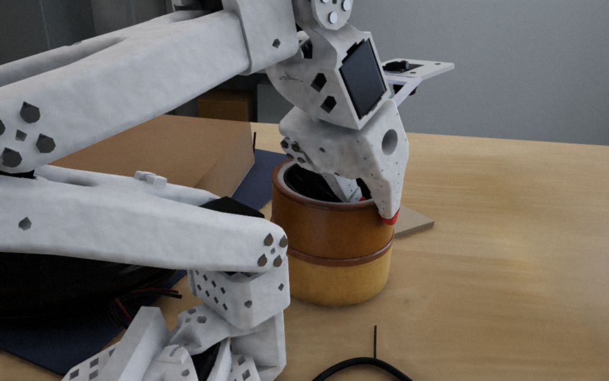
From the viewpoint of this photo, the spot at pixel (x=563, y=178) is 579mm away.
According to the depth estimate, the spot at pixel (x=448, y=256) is 410mm from the camera.
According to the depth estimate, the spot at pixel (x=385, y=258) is 349mm from the camera.
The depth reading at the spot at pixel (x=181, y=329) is 239mm.
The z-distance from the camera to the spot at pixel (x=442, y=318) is 336mm.
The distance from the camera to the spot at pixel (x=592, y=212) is 497mm.
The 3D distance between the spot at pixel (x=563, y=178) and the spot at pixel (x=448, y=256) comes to 266mm.
